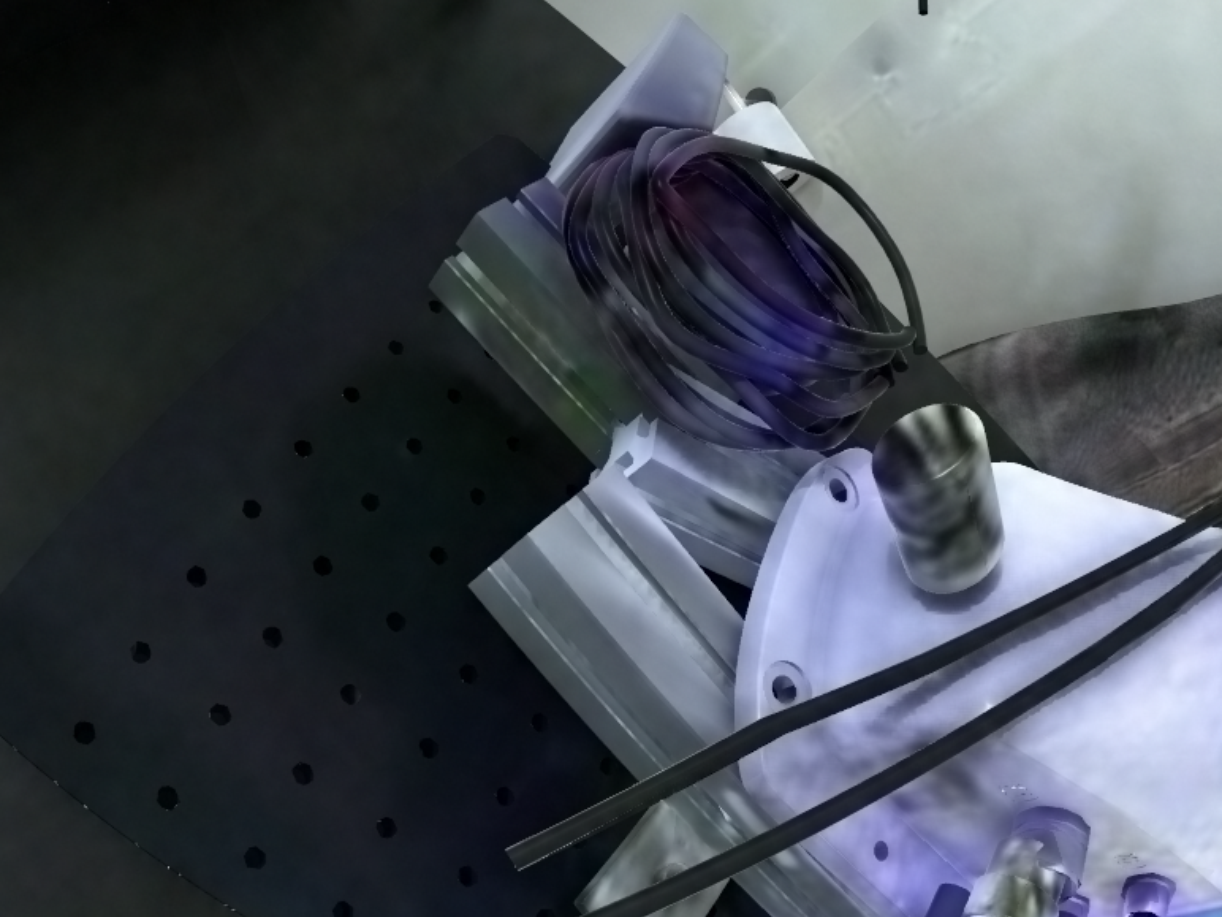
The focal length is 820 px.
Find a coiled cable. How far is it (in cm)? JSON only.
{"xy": [641, 277], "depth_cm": 22.6}
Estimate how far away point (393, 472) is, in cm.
23.0
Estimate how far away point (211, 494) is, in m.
0.189
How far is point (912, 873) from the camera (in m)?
0.218
